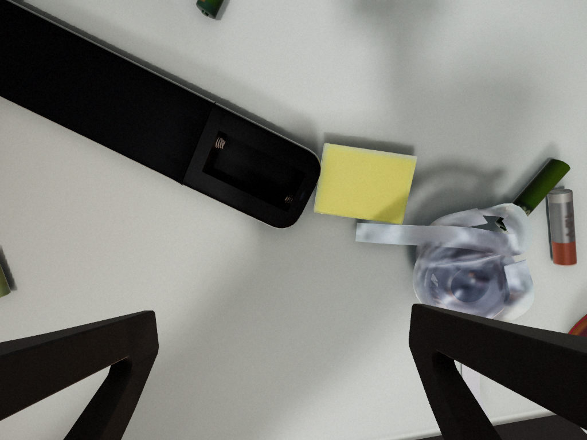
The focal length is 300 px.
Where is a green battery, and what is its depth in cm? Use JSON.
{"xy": [558, 169], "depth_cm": 15.5}
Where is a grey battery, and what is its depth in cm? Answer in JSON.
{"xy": [566, 234], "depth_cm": 16.2}
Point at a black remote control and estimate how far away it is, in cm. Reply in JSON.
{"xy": [66, 74], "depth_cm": 14.2}
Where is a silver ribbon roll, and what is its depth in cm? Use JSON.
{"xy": [483, 263], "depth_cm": 14.8}
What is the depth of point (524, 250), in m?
0.146
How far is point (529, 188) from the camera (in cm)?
16.1
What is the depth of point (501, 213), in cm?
15.9
